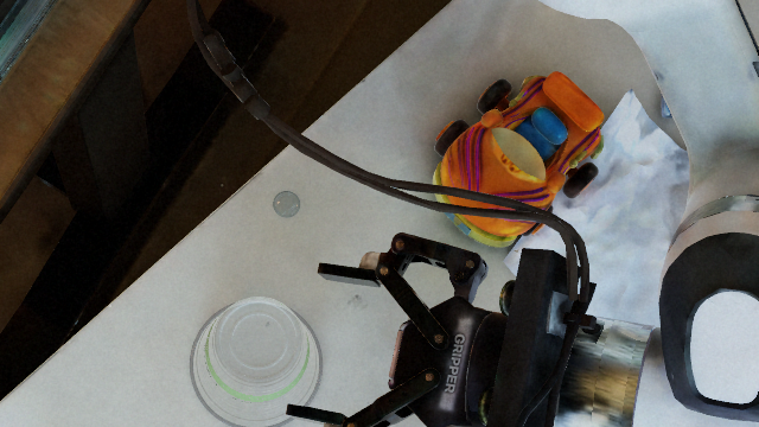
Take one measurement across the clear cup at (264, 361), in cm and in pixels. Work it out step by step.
Real span ≈ 8.9 cm
Edges: (189, 361), (322, 361)
Span in the image = 322 − 189 = 133 px
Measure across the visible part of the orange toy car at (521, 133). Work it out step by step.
Real span ≈ 10.0 cm
Edges: (460, 119), (601, 152)
Span in the image = √((601 − 460)² + (152 − 119)²) = 145 px
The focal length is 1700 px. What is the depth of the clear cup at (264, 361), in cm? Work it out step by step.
Depth = focal length × real span / span in the image = 1700 × 8.9 / 133 = 113.8 cm
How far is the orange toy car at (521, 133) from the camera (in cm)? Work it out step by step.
Depth = focal length × real span / span in the image = 1700 × 10.0 / 145 = 117.2 cm
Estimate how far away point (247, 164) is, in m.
2.29
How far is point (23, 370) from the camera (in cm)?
211.3
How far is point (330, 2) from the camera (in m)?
2.36
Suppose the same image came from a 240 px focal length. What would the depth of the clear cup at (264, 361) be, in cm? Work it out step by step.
Depth = focal length × real span / span in the image = 240 × 8.9 / 133 = 16.1 cm
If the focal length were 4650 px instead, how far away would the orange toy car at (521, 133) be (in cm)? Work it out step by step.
Depth = focal length × real span / span in the image = 4650 × 10.0 / 145 = 320.7 cm
